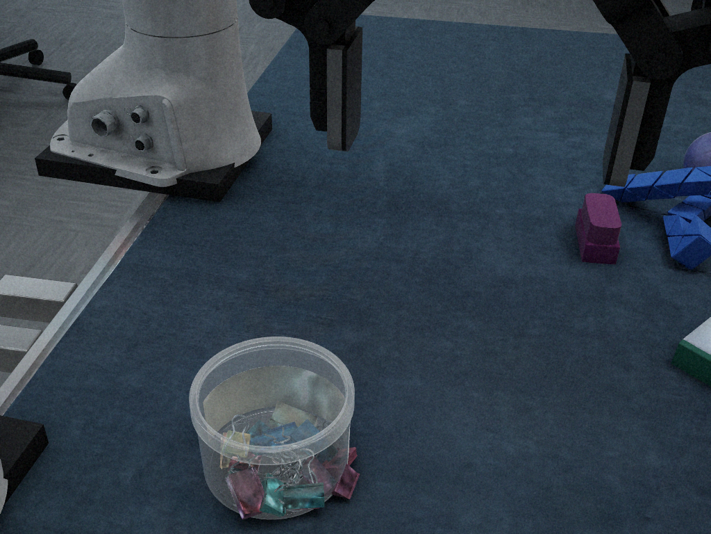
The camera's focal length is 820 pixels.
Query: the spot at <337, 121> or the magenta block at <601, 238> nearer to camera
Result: I'd say the spot at <337, 121>.
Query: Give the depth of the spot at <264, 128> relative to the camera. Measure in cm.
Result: It's about 94 centimeters away.
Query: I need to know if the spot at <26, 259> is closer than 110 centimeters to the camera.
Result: No.
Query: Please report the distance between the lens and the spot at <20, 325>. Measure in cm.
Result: Depth: 181 centimeters.
